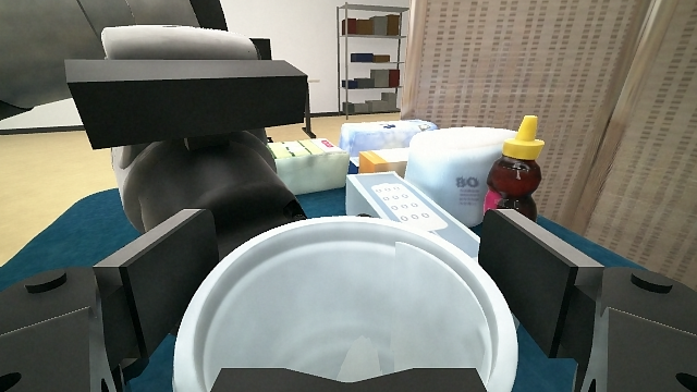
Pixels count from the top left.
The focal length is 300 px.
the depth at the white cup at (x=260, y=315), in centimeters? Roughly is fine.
around 9 cm

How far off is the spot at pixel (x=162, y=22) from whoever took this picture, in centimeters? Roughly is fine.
around 16 cm

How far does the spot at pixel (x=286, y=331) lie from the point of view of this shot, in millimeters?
around 105 mm

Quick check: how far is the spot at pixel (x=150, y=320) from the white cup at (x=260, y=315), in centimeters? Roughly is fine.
around 4 cm

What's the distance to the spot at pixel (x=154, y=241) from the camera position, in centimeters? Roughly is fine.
around 7 cm

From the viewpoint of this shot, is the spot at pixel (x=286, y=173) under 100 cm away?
yes

